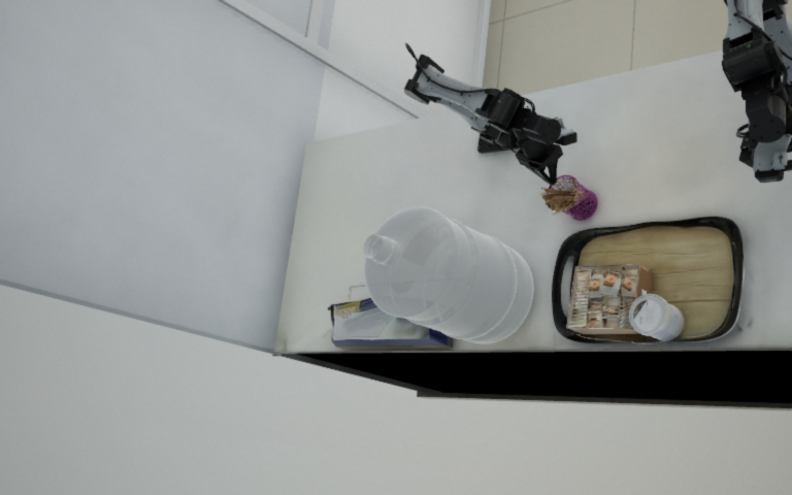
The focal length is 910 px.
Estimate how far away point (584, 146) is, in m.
2.306
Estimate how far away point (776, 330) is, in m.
1.869
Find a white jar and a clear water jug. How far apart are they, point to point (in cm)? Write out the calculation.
White jar: pixel (677, 326), depth ≈ 197.0 cm
Clear water jug: pixel (494, 281), depth ≈ 213.3 cm
Offset across the image ≈ 38.9 cm
Depth offset = 213.3 − 197.0 = 16.3 cm
Total distance = √(offset across the image² + depth offset²) = √(38.9² + 16.3²) = 42.2 cm
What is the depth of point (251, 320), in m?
2.799
